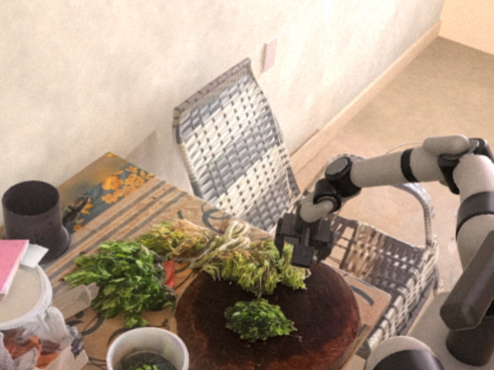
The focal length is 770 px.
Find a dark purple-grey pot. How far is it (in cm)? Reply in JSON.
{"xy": [43, 207], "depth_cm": 181.1}
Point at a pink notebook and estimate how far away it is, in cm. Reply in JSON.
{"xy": [10, 256], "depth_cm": 162.4}
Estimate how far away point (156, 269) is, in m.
1.67
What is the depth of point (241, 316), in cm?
159.0
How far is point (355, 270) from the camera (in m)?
2.46
